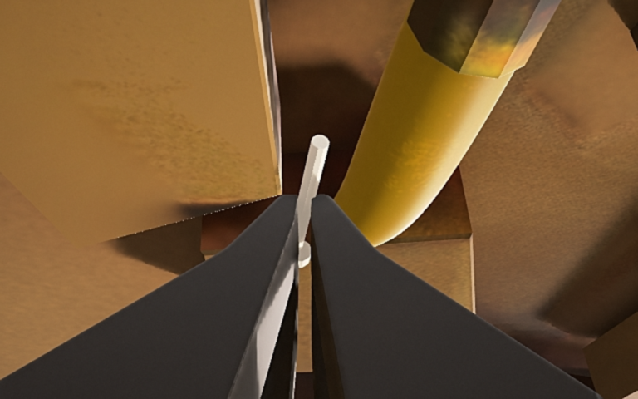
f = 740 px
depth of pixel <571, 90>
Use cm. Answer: Looks like 24.5cm.
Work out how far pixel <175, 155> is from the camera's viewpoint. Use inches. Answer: About 8.0in.
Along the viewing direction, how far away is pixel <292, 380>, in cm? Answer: Estimated at 11.4cm.
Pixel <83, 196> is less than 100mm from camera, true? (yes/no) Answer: no
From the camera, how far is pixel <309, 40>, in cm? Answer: Its depth is about 22.3cm.
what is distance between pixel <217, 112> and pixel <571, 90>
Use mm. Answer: approx 123mm
